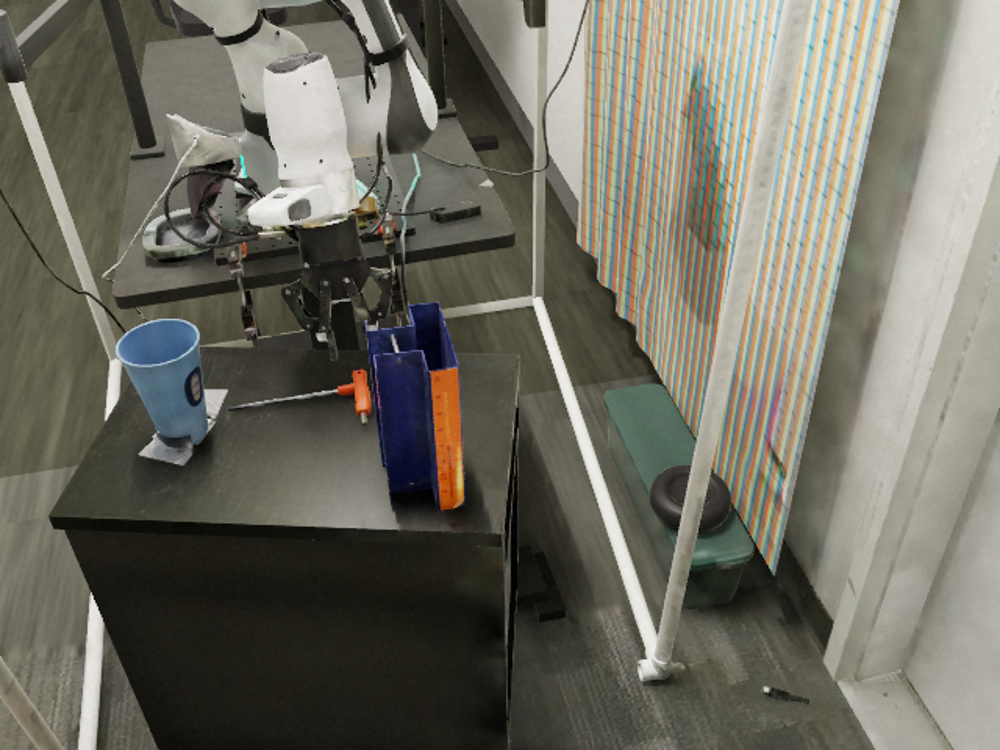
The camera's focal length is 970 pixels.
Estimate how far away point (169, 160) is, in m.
1.745
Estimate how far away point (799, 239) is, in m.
1.674
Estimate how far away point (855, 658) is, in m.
1.950
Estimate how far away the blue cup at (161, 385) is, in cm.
111.8
